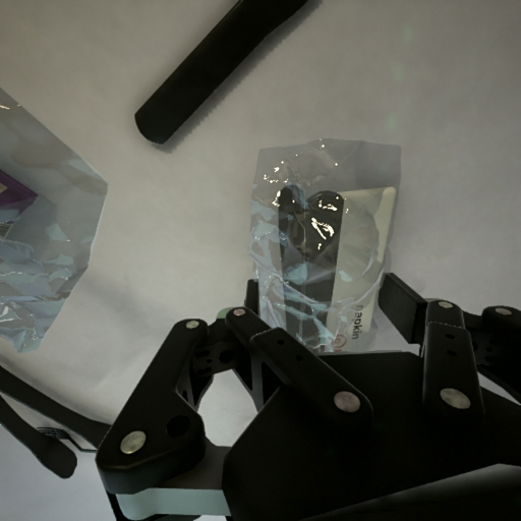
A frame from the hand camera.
Report the horizontal and vertical correction that brings the gripper in line with the black utensil at column 62, row 433.
=> left by 23.9 centimetres and down by 19.6 centimetres
How far should I advance the hand so its fingertips are level with the black utensil at column 62, row 433?
=> approx. 5.6 centimetres
